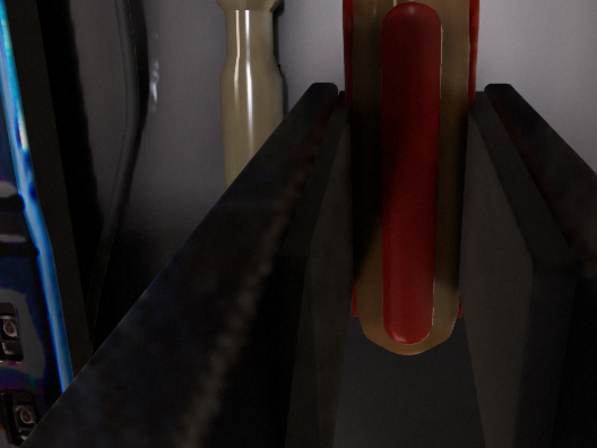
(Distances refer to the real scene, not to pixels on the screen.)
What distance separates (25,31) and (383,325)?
9.5cm

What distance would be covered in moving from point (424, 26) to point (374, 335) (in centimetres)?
4.7

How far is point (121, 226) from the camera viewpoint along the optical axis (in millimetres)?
160

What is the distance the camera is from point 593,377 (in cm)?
3.7

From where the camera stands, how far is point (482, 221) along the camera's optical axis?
2.58 inches

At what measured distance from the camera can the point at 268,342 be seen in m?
0.042

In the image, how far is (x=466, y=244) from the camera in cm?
8.0

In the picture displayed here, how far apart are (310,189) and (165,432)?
31 mm

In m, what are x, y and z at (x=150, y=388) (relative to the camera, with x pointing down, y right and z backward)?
(0.008, -0.007, -0.031)

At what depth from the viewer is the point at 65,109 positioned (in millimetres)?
154

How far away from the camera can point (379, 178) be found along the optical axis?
0.268 ft

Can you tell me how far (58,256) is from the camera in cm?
13.9

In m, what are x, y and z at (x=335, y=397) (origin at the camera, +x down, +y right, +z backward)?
(0.019, 0.004, -0.066)

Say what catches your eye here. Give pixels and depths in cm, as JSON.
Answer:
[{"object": "red brown handled screwdriver", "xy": [411, 46], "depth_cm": 7.1}, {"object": "beige screwdriver", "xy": [264, 95], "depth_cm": 13.2}]

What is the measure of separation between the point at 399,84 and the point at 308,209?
1.19 inches
